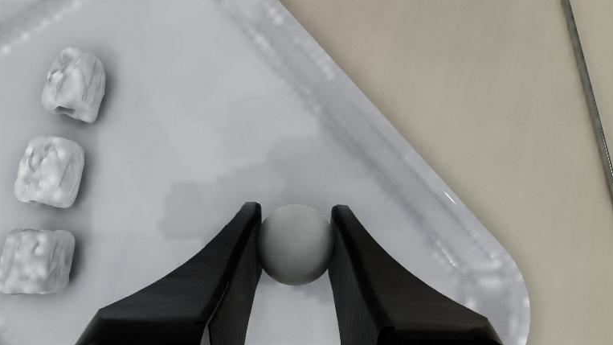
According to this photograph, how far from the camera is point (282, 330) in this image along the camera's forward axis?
0.487 ft

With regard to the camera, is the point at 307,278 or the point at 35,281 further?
the point at 35,281

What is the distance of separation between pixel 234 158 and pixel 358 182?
0.06 meters

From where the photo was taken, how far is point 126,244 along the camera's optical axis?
15.4 centimetres

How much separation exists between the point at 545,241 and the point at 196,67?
0.19m

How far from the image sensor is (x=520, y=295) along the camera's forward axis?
0.453ft

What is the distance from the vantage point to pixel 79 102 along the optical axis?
0.491ft

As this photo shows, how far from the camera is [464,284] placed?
153 millimetres

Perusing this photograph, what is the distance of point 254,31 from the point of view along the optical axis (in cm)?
17.4

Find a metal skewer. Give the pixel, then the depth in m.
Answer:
(606, 154), 0.168 m

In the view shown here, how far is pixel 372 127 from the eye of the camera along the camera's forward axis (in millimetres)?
152

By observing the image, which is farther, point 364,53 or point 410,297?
point 364,53

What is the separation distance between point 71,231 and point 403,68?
0.17 m

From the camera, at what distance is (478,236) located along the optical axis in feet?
0.47

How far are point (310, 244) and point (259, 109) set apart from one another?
8.3 cm

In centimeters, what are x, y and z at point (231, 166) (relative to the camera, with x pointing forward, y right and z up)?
(16.2, -3.5, 0.3)

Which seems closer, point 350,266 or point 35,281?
point 350,266

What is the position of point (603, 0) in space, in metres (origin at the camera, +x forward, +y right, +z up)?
(0.190, 0.162, 0.094)
